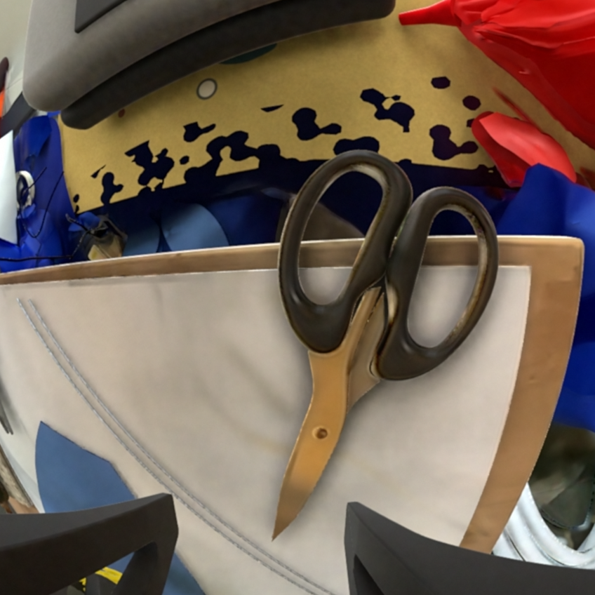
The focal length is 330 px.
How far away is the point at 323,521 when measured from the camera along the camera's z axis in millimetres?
140

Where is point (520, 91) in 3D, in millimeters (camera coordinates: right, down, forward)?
(295, -270, 305)

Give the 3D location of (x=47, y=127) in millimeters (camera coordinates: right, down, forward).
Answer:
(-476, -321, 441)

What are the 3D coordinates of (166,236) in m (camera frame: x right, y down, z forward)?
(-0.172, -0.080, 0.405)

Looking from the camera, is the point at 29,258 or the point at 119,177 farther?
the point at 119,177

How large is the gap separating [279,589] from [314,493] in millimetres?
121

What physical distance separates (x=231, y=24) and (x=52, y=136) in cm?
42.3

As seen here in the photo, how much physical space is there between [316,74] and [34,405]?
0.461 metres

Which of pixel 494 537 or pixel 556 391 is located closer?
pixel 556 391

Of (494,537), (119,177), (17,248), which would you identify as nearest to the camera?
(494,537)

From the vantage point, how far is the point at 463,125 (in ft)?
1.107

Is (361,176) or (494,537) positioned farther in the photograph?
(361,176)

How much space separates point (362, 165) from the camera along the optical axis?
0.093 metres

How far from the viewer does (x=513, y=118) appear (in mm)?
277

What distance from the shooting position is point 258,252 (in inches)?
4.59

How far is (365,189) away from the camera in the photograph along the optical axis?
385 mm

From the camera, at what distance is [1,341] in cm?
16.9

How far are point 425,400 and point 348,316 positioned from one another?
0.156ft

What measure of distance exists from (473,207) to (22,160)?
77.0 centimetres

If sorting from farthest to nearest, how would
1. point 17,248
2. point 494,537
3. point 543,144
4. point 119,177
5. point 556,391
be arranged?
point 17,248 → point 119,177 → point 543,144 → point 494,537 → point 556,391

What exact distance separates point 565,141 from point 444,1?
242 millimetres

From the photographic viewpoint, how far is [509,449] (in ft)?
0.375

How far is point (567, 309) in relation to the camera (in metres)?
0.097
